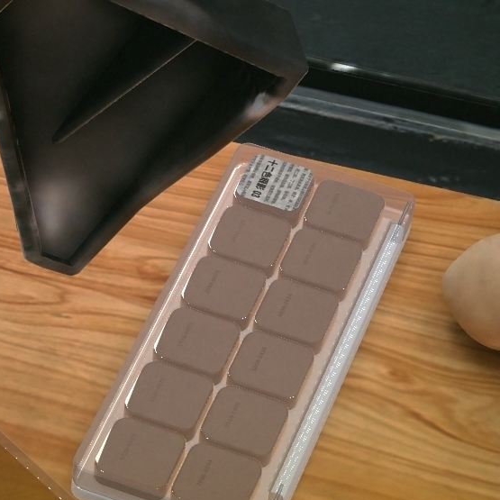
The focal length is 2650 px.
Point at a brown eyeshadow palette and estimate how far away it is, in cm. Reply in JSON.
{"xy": [295, 225], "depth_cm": 72.4}
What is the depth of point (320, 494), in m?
0.676
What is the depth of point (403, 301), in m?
0.725
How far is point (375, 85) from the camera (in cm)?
78.7
